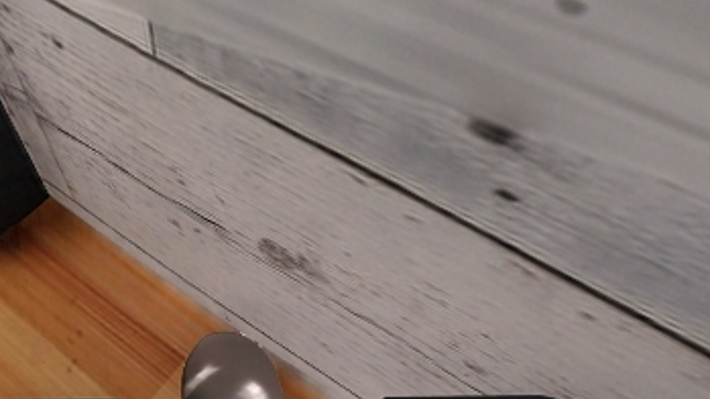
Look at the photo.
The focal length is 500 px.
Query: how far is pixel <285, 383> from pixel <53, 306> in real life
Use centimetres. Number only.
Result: 10
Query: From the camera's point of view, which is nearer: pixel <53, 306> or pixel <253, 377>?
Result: pixel <253, 377>
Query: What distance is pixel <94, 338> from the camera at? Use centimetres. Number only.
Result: 18
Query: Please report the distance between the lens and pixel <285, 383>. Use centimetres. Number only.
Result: 18
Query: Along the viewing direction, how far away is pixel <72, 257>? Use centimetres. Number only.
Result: 20
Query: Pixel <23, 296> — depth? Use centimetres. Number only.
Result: 18
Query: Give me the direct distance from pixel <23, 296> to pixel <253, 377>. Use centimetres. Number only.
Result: 11
